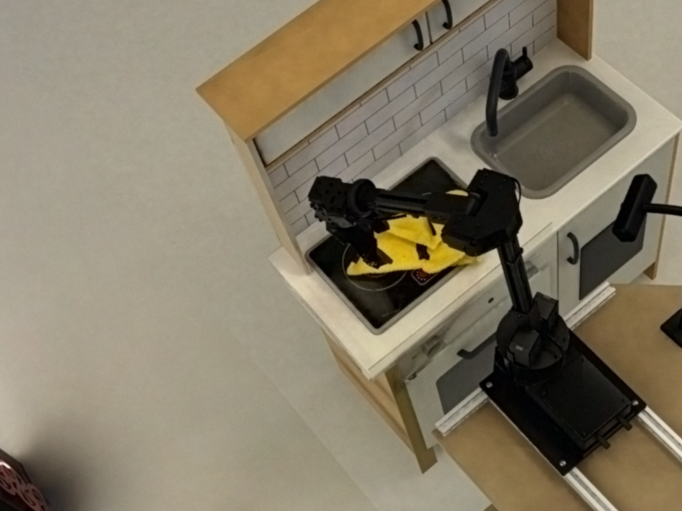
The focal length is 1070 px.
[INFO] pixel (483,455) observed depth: 1.53m
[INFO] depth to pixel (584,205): 1.68m
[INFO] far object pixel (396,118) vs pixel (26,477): Pixel (26,477)
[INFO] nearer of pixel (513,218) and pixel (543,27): Pixel (513,218)
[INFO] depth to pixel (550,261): 1.75m
